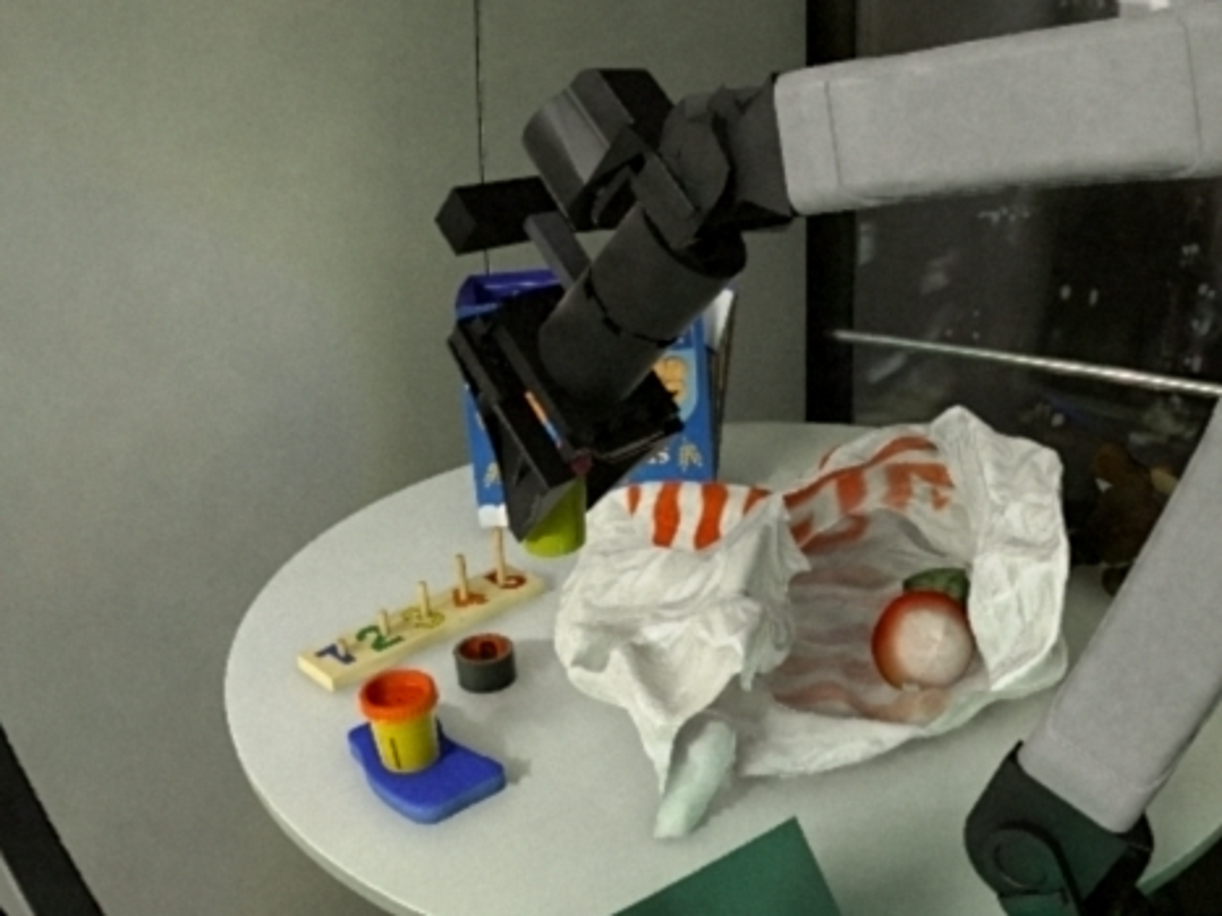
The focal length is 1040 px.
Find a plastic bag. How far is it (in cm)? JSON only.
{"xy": [699, 624], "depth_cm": 59.0}
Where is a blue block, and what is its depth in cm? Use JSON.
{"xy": [464, 775], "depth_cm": 61.4}
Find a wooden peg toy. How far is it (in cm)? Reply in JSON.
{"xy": [459, 600], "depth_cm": 84.2}
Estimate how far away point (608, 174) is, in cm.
45.1
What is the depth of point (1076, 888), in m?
0.391
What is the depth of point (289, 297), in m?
1.173
